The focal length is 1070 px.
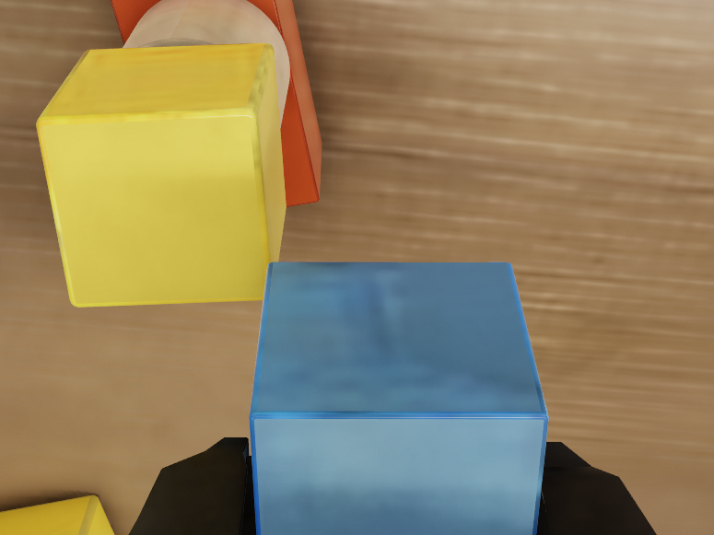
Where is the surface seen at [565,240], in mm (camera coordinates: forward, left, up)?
(248, -48, 6)

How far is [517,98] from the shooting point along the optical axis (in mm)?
230

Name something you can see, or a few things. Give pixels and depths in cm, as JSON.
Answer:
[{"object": "blue block", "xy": [363, 420], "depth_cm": 10.5}, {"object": "yellow cube", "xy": [181, 140], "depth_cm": 14.0}]

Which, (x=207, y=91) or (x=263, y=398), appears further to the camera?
(x=207, y=91)

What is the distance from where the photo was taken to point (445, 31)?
0.731 ft

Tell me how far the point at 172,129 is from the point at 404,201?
0.359ft

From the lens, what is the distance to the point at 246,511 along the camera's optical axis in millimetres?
122

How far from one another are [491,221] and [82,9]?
10.1 cm

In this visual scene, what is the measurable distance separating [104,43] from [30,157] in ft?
0.106

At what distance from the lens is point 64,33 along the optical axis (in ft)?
0.731

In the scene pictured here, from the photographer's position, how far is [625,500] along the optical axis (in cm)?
12.2

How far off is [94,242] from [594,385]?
158 millimetres

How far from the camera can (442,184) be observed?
0.789 ft

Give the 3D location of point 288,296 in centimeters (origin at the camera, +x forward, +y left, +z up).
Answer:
(12.4, 0.8, -0.3)

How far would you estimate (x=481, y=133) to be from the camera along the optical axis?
234 millimetres

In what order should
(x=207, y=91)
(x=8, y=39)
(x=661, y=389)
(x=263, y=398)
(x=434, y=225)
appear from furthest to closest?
1. (x=661, y=389)
2. (x=434, y=225)
3. (x=8, y=39)
4. (x=207, y=91)
5. (x=263, y=398)

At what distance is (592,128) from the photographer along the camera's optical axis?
23.4 cm

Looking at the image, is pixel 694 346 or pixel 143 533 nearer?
pixel 143 533
